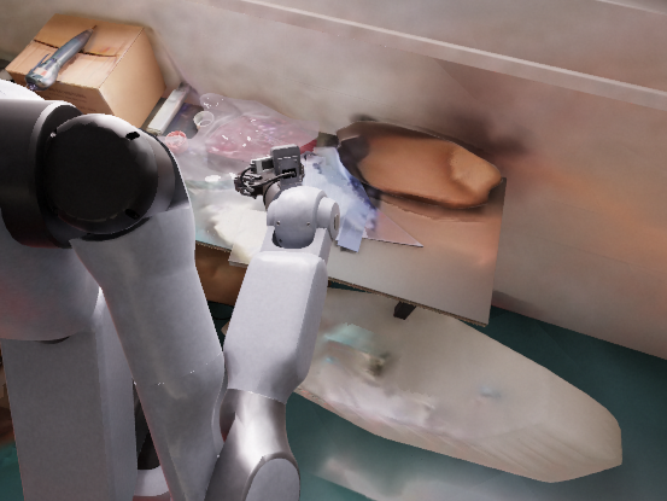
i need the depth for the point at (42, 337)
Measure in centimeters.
roughly 53.2 centimetres
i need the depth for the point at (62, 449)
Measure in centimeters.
roughly 66.2 centimetres
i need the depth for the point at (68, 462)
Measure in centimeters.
roughly 67.1 centimetres
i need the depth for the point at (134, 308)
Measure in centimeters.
roughly 33.5 centimetres
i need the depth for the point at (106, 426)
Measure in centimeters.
roughly 66.8 centimetres
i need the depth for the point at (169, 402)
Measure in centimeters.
roughly 34.8 centimetres
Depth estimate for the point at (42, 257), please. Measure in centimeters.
roughly 36.5 centimetres
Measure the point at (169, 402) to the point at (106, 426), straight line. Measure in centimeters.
roughly 44.1 centimetres
